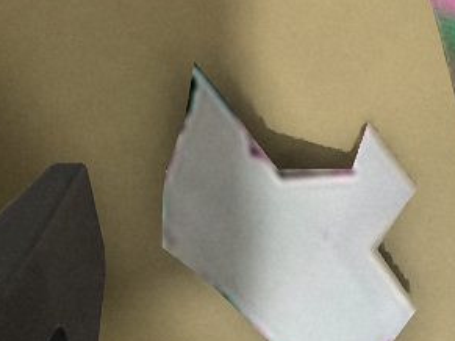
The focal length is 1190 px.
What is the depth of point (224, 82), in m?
0.252
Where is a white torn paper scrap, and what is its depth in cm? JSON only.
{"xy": [286, 271], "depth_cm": 24.1}
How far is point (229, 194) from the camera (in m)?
0.237
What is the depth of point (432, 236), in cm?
25.5
